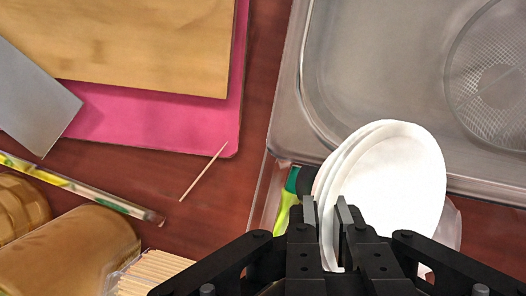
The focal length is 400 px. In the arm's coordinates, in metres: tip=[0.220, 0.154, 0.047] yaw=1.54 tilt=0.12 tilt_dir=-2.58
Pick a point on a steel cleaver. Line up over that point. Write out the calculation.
Steel cleaver: at (24, 83)
Where the gripper would land: (323, 213)
Gap right in the picture ≈ -0.291 m
Gap up in the picture ≈ 0.068 m
Picture right, in the arm's axes = (cos(yaw), sin(yaw)) = (cos(1.54), sin(1.54)) = (0.031, 1.000)
Picture up, in the arm's axes = (-sin(yaw), cos(yaw)) = (-1.000, 0.031)
Move = gap right × picture right + gap up × picture up = -0.291 × (0.031, 1.000) + 0.068 × (-1.000, 0.031) = (-0.077, -0.289) m
Goal = tip + move = (0.220, 0.154) + (-0.077, -0.289) = (0.143, -0.135) m
Distance to move = √((-0.077)² + (-0.289)²) = 0.299 m
Lined up to begin with (within 0.02 m)? 0.299 ≥ 0.02, so no
